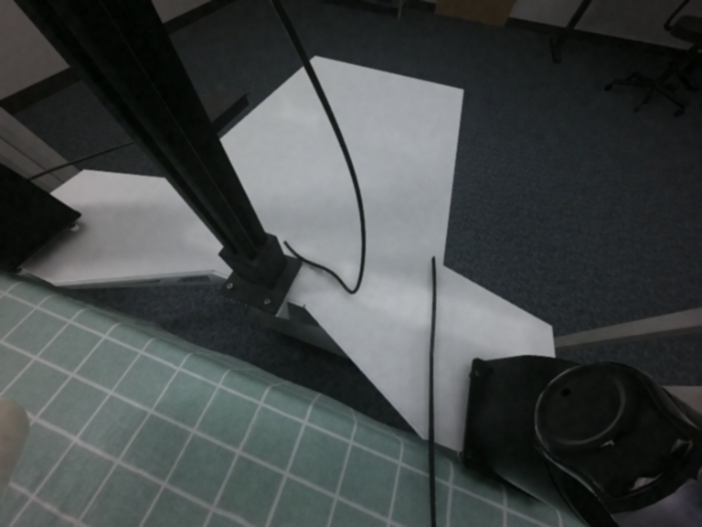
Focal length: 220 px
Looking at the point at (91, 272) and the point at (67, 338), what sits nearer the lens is the point at (67, 338).
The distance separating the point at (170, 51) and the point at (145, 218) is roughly 309mm.
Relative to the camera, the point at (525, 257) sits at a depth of 1218mm.
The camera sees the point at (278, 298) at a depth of 264mm.
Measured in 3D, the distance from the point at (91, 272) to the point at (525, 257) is 1581mm.
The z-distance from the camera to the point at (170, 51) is 98mm.
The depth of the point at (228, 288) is 263mm.
